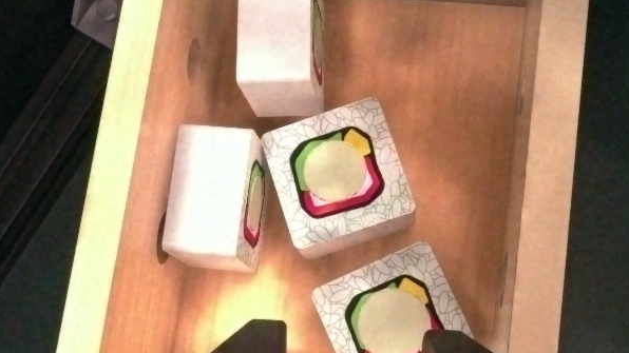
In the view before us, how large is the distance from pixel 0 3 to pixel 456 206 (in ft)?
0.489

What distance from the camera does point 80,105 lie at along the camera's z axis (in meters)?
0.308

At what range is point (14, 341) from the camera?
0.312m

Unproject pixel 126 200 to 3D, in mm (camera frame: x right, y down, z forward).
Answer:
(-46, 6, 233)

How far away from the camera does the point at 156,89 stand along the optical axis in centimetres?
24.7

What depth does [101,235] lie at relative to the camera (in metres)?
0.232

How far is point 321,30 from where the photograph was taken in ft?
0.986

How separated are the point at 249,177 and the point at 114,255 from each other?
5.3cm

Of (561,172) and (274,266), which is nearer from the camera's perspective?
(561,172)

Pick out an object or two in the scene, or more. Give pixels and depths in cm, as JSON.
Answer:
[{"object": "white patterned block", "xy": [379, 322], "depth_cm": 26.5}]

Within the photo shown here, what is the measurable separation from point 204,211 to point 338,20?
0.279 ft

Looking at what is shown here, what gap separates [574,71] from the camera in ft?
0.746

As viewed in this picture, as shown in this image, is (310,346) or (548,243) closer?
(548,243)

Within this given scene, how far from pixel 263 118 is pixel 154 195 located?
0.202 ft

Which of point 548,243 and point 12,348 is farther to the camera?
point 12,348

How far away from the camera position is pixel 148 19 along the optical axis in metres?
0.244

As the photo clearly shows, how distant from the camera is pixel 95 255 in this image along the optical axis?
0.231m

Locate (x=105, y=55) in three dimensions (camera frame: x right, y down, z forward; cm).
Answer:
(-6.8, -4.0, 31.1)
